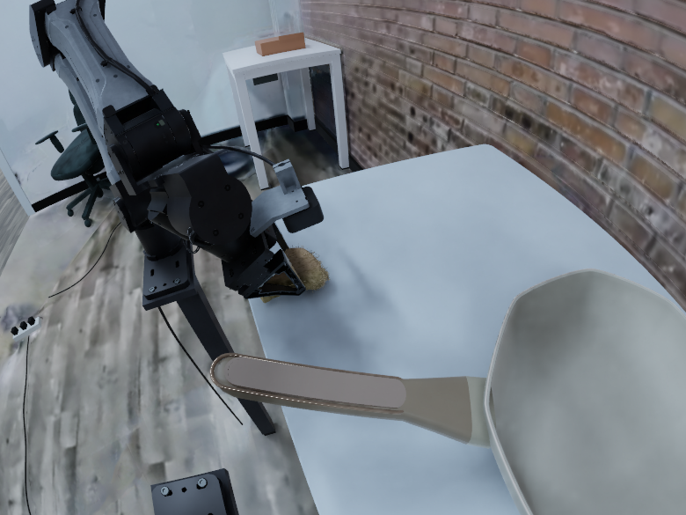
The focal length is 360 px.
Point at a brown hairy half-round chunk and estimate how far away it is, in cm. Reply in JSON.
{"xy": [317, 277], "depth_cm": 44.5}
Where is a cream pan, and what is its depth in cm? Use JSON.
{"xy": [627, 439], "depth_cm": 25.0}
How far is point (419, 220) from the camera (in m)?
0.533
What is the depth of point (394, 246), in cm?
49.9
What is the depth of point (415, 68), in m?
1.073
